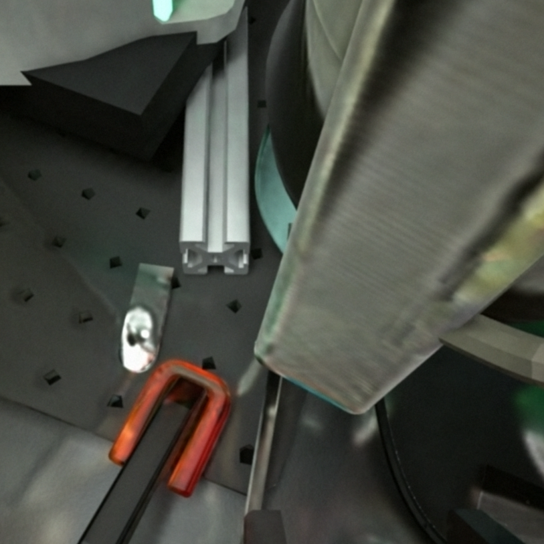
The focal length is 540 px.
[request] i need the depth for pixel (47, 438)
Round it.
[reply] Around 19 cm.
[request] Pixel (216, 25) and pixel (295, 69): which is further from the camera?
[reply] Pixel (216, 25).
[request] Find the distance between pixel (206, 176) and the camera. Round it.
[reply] Around 21 cm.
